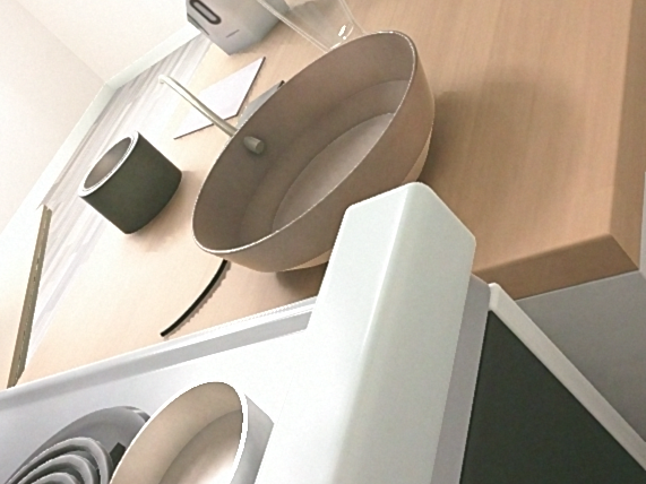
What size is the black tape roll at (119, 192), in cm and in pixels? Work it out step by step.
Physical span ≈ 9.1 cm
Opposite edges: (101, 215), (160, 151)
Span in pixels = √((160 − 101)² + (215 − 151)²) = 87 px
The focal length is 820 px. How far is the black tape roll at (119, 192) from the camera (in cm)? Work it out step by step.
Depth = focal length × physical span ÷ span in pixels = 820 × 9.1 ÷ 87 = 85.8 cm
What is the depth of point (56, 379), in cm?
66.0
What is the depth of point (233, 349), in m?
0.509
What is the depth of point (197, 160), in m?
0.888
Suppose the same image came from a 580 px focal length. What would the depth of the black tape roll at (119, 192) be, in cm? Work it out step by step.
Depth = focal length × physical span ÷ span in pixels = 580 × 9.1 ÷ 87 = 60.7 cm
